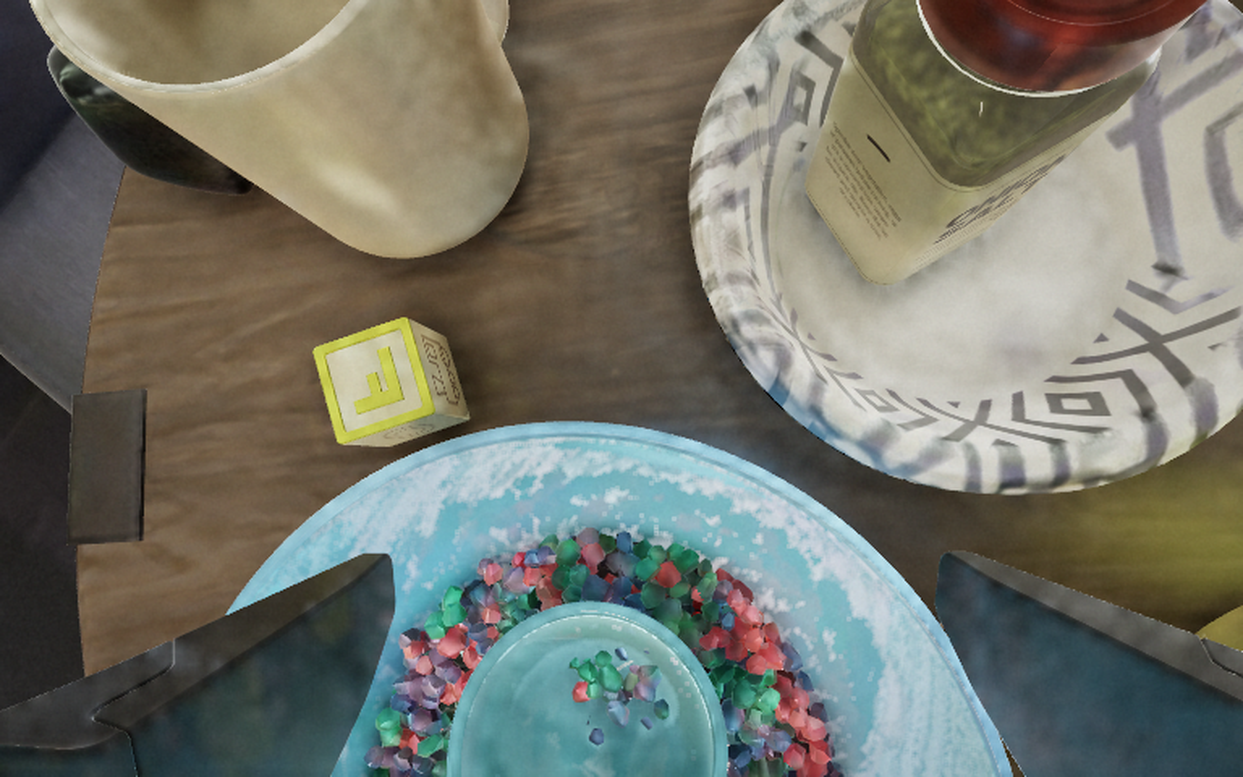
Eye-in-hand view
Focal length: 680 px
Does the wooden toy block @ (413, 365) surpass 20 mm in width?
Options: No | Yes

Yes

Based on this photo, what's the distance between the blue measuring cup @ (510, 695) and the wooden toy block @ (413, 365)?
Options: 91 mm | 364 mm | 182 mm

91 mm

